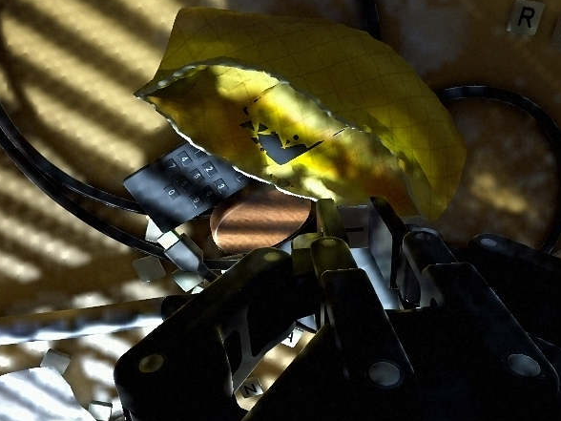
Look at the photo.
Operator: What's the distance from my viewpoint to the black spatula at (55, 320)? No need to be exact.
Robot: 30cm
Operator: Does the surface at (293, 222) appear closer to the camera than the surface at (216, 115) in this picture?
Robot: No
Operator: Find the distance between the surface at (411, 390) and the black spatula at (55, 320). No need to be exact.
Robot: 29cm
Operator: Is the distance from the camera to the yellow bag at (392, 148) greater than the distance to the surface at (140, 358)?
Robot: Yes
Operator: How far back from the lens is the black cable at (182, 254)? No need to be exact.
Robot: 29cm
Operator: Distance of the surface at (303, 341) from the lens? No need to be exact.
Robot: 35cm
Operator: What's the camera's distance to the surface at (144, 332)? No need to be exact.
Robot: 34cm
